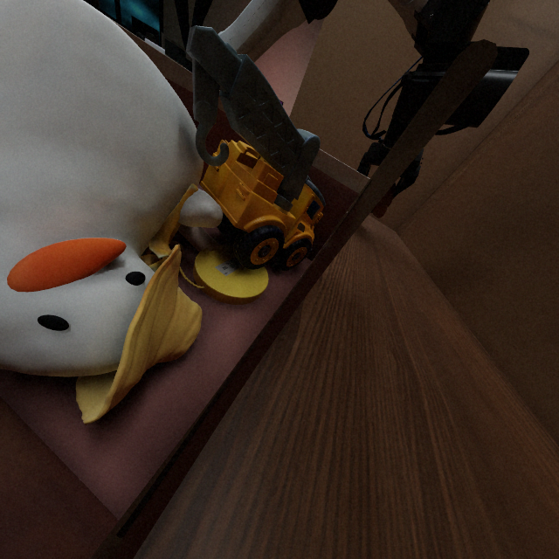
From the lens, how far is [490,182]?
0.436 metres

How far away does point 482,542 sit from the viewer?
0.072m

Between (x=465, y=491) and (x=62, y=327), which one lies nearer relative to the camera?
(x=62, y=327)

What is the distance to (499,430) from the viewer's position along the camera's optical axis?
127 millimetres

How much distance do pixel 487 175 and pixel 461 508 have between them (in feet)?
2.467

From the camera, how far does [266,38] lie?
0.342m

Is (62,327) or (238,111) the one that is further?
(238,111)

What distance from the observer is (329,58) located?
27.80 inches

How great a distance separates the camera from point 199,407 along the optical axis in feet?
0.201

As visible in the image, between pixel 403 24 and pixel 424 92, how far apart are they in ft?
2.557

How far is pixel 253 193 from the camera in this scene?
0.265 ft

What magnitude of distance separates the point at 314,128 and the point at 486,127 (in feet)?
2.178

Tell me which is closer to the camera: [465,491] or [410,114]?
[465,491]

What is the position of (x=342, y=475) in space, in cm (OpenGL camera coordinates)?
(2.6, -8.1, -6.8)

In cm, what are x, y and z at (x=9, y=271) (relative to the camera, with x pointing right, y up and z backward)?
(-5.7, 0.2, -3.4)

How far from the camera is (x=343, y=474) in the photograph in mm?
68

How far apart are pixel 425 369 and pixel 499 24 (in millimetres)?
1137
